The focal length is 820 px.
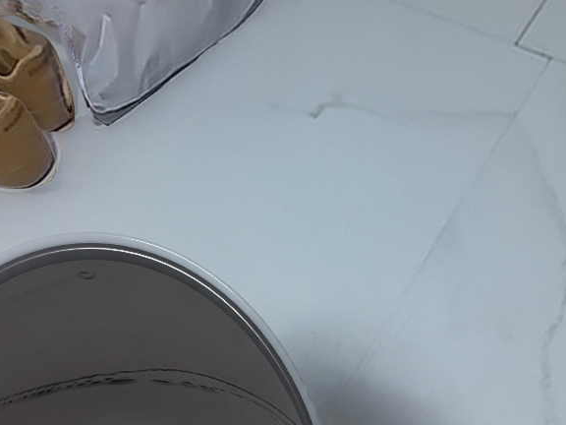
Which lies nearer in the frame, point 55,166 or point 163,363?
point 163,363

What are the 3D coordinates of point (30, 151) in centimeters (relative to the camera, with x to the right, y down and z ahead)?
(-30.8, -7.5, 100.1)

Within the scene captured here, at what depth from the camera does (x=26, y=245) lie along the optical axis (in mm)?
197

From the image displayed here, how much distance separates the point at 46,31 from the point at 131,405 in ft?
3.319

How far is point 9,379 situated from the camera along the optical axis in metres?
0.226

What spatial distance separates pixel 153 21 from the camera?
112.6 centimetres

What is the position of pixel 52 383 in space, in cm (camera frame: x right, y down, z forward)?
(-6.7, 4.9, 23.7)

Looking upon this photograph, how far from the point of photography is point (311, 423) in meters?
0.195

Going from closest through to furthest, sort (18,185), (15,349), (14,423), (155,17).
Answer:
(15,349)
(14,423)
(18,185)
(155,17)

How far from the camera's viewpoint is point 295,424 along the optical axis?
204mm

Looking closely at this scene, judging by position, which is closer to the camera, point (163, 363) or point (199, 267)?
point (199, 267)

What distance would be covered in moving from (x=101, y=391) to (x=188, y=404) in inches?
1.05

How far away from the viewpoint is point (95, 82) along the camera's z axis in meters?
1.094

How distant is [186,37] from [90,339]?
37.93 inches

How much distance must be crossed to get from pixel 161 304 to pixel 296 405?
4.4 cm

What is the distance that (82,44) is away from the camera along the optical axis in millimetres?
1105

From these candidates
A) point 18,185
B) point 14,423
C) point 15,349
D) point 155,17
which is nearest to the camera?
point 15,349

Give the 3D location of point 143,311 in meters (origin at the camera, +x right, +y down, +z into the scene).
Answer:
(-0.036, 0.026, 0.215)

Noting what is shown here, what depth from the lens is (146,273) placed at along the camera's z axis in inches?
7.89

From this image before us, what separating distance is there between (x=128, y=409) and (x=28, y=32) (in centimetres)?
86.8

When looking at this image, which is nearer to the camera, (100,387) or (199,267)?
(199,267)

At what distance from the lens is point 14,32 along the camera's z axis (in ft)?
3.384

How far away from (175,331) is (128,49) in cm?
94.1
